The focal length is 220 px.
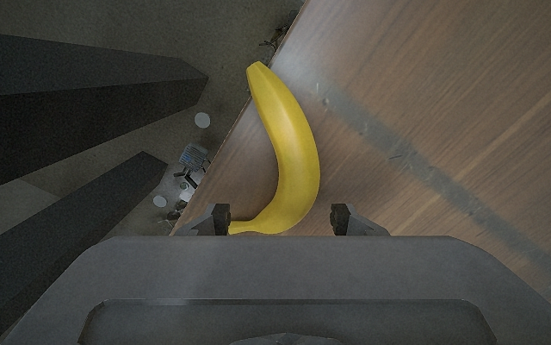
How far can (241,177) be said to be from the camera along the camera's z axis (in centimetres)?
22.7

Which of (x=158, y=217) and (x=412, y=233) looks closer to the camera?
(x=412, y=233)

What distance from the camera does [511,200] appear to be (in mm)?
236

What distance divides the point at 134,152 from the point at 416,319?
4.337 ft

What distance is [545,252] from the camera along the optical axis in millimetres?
266

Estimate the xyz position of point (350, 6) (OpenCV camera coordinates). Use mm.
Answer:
(57, -125, 166)

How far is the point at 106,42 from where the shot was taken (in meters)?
0.93

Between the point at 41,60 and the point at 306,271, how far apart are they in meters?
0.49

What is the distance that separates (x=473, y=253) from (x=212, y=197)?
0.21 metres

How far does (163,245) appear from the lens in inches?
4.36

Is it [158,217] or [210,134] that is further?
[158,217]

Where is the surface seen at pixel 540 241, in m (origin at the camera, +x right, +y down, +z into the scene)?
(0.313, 0.082, 0.260)

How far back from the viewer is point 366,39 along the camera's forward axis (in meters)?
0.17

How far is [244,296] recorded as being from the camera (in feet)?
0.28

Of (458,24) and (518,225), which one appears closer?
(458,24)

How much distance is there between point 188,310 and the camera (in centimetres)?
8.4

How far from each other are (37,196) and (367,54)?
1716 mm
